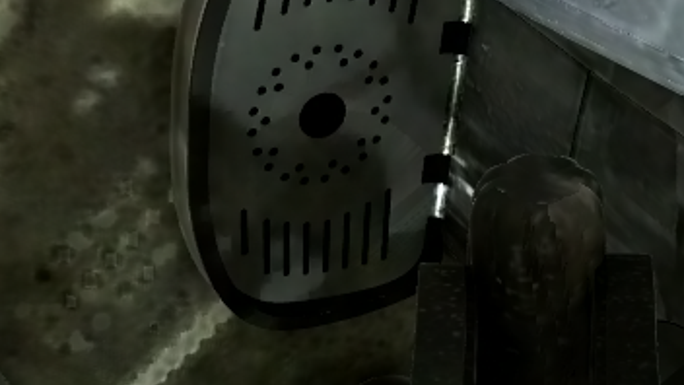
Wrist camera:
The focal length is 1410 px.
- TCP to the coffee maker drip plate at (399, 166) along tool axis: 31 centimeters.
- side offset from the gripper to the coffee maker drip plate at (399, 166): 5 centimeters to the left.
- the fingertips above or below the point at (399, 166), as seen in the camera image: Below.
